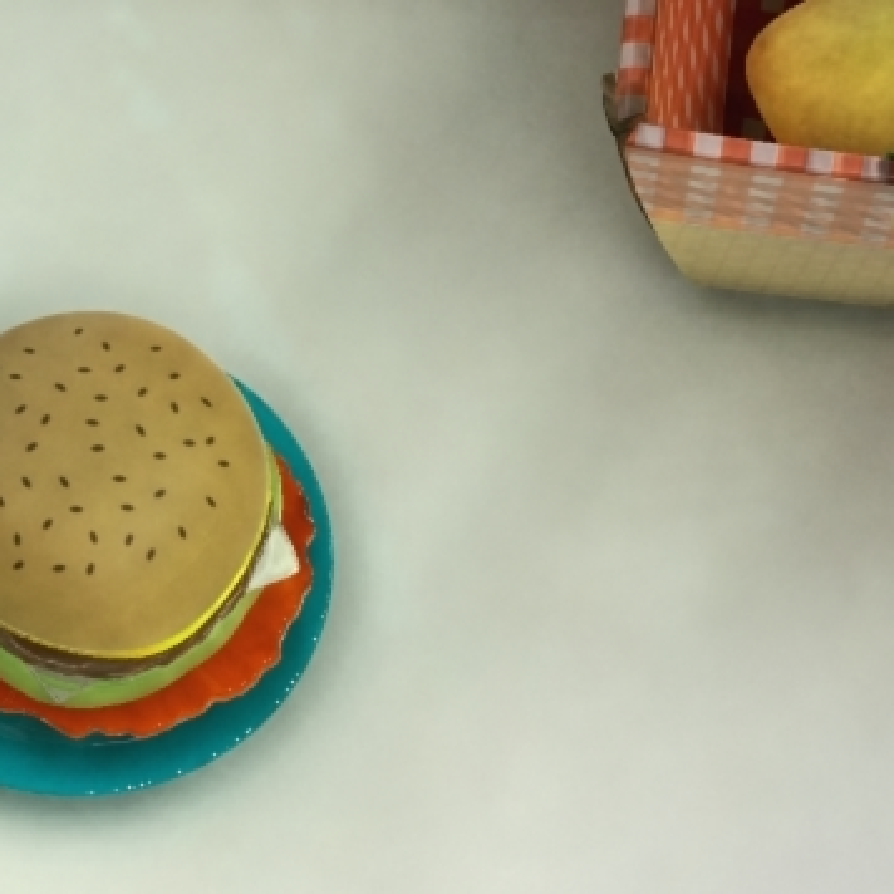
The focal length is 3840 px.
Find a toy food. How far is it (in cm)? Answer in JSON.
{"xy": [229, 671], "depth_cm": 72.7}
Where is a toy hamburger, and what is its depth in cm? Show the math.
Position in the image: (101, 468)
Opposite edges: (14, 630), (166, 326)
Size in the image = √((166 − 14)² + (630 − 326)²) = 340 px
Physical size ≈ 6.4 cm
Distance = focal length × physical size ÷ size in the image = 3840 × 6.4 ÷ 340 = 72.3 cm
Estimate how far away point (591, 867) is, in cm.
73.6
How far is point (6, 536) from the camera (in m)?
0.69
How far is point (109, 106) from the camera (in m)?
0.80
